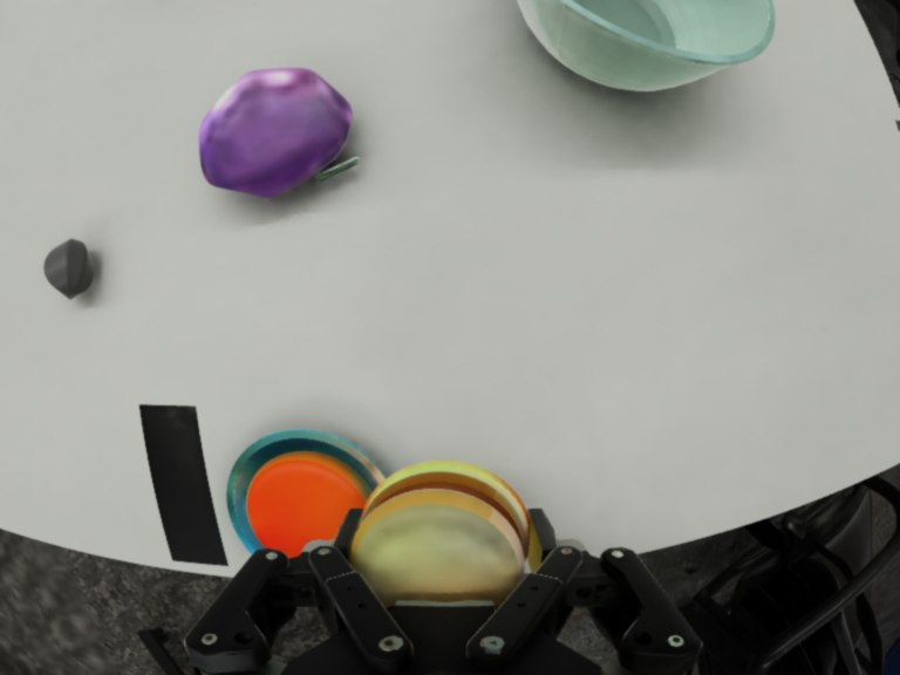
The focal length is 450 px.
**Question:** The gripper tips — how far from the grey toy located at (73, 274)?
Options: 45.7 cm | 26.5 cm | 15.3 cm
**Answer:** 26.5 cm

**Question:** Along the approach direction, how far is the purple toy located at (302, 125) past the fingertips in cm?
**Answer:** 0.7 cm

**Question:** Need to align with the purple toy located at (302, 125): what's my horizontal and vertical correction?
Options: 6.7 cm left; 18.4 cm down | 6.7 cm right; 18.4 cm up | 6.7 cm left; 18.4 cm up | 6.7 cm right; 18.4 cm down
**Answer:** 6.7 cm left; 18.4 cm up

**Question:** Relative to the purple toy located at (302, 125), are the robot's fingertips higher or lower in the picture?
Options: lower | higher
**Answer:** lower

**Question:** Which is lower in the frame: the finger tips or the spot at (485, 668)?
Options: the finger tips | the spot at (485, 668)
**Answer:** the spot at (485, 668)

